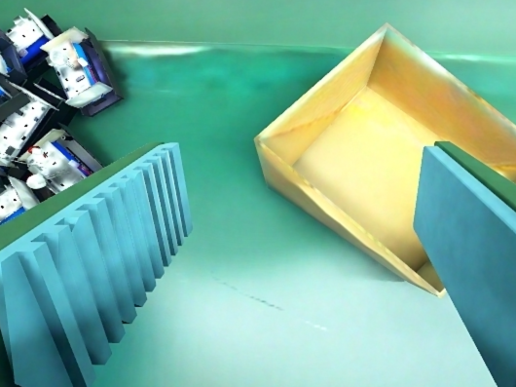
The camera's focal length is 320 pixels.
What would it take, sideways and vertically, for the arm to point at the spot at (347, 335)? I need it in millimeters. Use a full sentence.
=> Aligning the claw with the spot at (347, 335) in the gripper's own frame takes 39 millimeters right and 243 millimeters down.
How much left-right adjustment before the fingers are lined up with the spot at (375, 1)? I need it in millimeters. Use a full sentence.
=> The off-center distance of the spot at (375, 1) from the gripper centerline is 78 millimeters right.
Is the spot at (375, 206) beyond where the jaws end up after a 340 millimeters advance along their pointing direction?
=> nope
How far back from the lens is the spot at (347, 335)? I need it in millimeters. Use a full sentence.
=> Judging by eye, the spot at (347, 335) is 331 millimeters from the camera.
To aim at the spot at (375, 206), where should the TCP go, across and up or down? I need it in millimeters. Use a full sentence.
=> To point right at the spot at (375, 206), I need to shift 69 millimeters right and 126 millimeters down.
How far does the TCP still need to travel forward to reach the level of the spot at (375, 1)? I need it in millimeters. Use a full sentence.
=> Along the gripper's pointing direction, the spot at (375, 1) lies ahead of the fingertips by 375 millimeters.
What vertical offset, in the gripper frame, lies between the spot at (375, 1) and the gripper's approach axis? I need it in millimeters. Use a full sentence.
=> The tool-frame vertical offset from the gripper line to the spot at (375, 1) comes out to 79 millimeters up.
